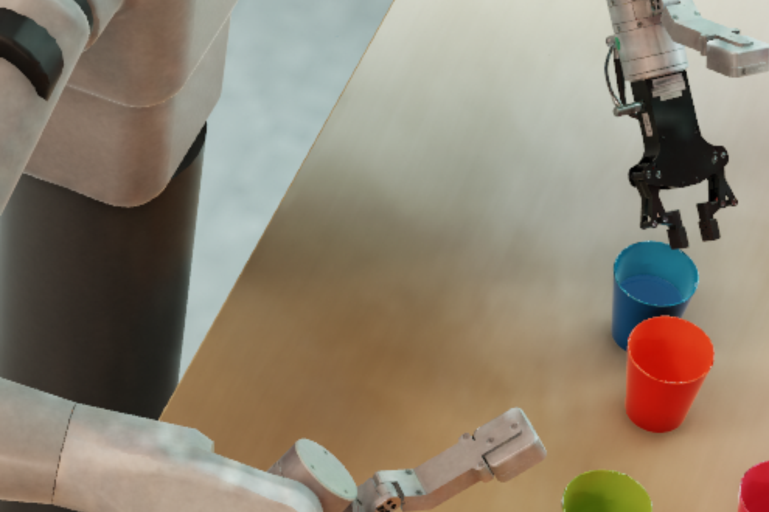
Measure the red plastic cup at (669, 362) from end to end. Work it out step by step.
Actual span ≈ 9.9 cm
Edges: (667, 431), (672, 316)
Span in the image = √((672 − 667)² + (431 − 316)²) = 115 px
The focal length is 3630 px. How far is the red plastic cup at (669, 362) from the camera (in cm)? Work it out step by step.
Depth = focal length × actual span / span in the image = 3630 × 9.9 / 115 = 312.5 cm
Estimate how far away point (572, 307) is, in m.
3.19
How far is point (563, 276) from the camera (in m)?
3.22
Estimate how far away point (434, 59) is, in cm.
336.2
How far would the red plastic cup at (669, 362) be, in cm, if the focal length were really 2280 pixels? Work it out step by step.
Depth = focal length × actual span / span in the image = 2280 × 9.9 / 115 = 196.3 cm
